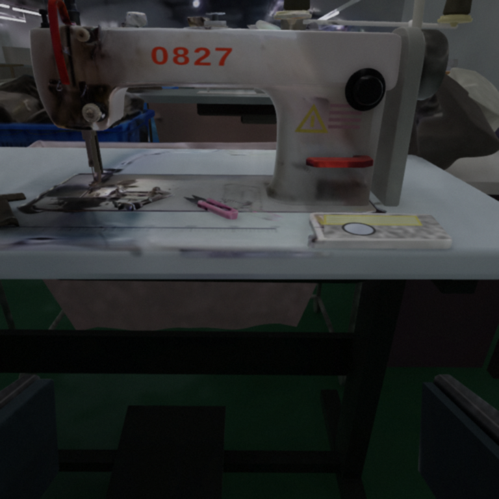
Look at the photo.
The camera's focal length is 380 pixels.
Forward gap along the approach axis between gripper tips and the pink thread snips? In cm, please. 43.4 centimeters.
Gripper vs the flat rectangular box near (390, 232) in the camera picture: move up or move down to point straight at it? Up.
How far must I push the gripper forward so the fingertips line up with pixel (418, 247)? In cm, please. 34.2 centimeters.
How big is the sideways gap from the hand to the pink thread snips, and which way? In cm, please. 4.7 centimeters left.
